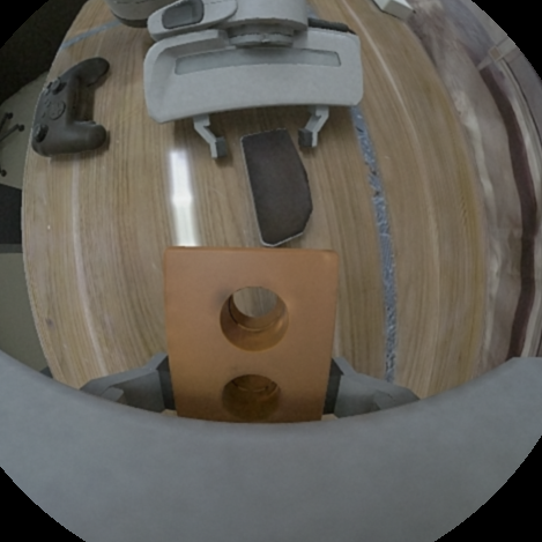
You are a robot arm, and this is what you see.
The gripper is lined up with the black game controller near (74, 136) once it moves 7.6 inches to the left and 6.8 inches up.
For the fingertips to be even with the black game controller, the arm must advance 3.4 inches.
